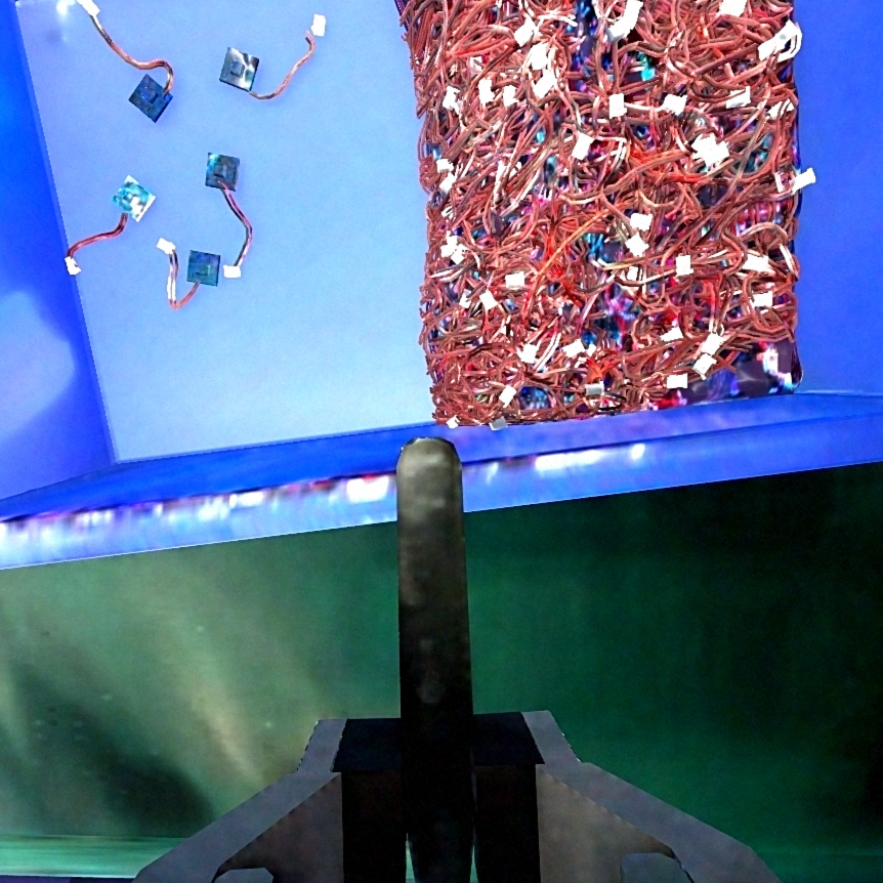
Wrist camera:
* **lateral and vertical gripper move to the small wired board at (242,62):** left: 5.8 centimeters, up: 18.0 centimeters
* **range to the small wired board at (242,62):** 14.5 centimeters
